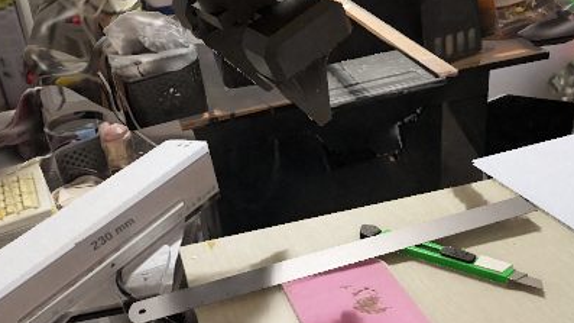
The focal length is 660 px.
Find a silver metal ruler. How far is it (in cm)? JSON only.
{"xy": [207, 291], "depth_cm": 49.7}
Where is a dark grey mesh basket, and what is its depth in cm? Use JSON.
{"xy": [156, 89], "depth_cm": 93.0}
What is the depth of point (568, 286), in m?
0.479
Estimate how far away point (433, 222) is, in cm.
54.9
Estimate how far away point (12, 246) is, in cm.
68.0
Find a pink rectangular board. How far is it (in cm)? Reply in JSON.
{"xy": [340, 307], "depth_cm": 46.9}
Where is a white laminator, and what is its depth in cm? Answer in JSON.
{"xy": [158, 203], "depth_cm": 77.0}
